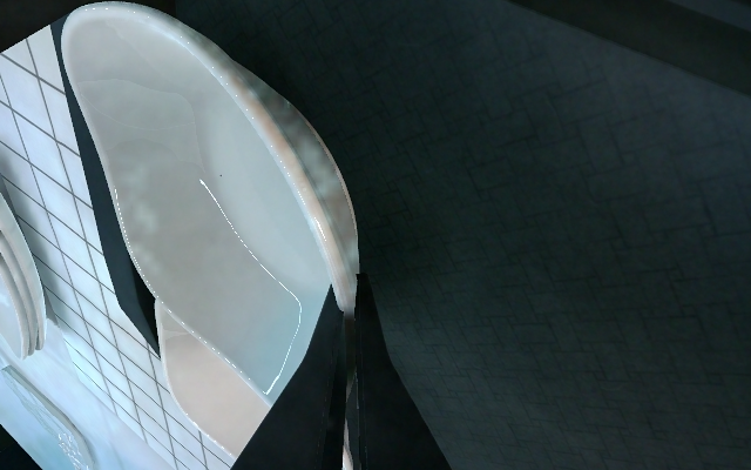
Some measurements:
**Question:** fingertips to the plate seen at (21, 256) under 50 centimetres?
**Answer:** Yes

